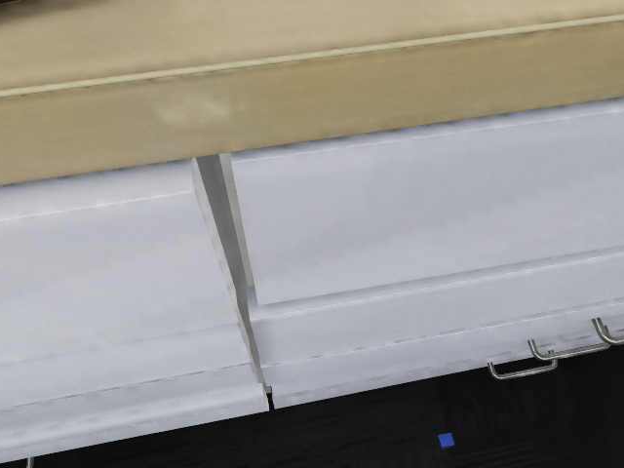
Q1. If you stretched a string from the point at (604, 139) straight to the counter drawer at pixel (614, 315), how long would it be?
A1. 41.1 centimeters.

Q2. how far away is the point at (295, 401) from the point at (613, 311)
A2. 42.9 centimeters.

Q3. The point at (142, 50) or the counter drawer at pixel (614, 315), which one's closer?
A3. The point at (142, 50).

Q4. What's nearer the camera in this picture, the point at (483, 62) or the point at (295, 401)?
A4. The point at (483, 62).

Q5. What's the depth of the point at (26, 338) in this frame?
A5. 22.1 centimeters.

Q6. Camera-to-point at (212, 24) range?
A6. 11.1 centimeters.

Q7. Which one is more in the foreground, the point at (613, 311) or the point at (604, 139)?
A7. The point at (604, 139).

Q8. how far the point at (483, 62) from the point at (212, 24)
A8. 6.5 centimeters.

